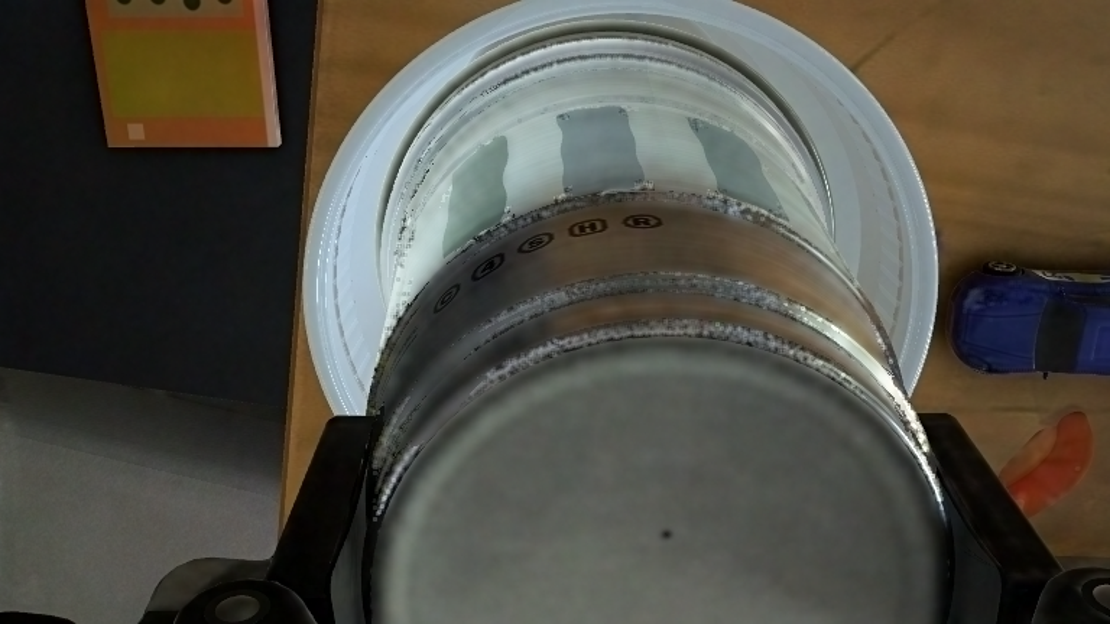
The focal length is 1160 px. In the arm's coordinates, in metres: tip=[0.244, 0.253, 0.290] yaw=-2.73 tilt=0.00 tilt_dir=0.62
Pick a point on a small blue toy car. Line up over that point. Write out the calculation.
Small blue toy car: pixel (1012, 337)
Spot straight below the gripper: (594, 134)
Gap right in the image: about 0.124 m
Gap up in the image: about -0.058 m
Image right, in the arm's axes = (cos(yaw), sin(yaw)) = (cos(-2.73), sin(-2.73)) = (-0.916, -0.400)
Image up, in the arm's axes = (-sin(yaw), cos(yaw)) = (0.400, -0.916)
Move = gap right * image right + gap up * image up = 0.124 * (-0.916, -0.400) + (-0.058) * (0.400, -0.916) = (-0.137, 0.004) m
New position = tip + move = (0.244, 0.253) + (-0.137, 0.004) = (0.107, 0.257) m
Distance to move = sqrt((-0.137)^2 + 0.004^2) = 0.137 m
Lined up before the move (within 0.02 m)? 0.137 >= 0.02, so no
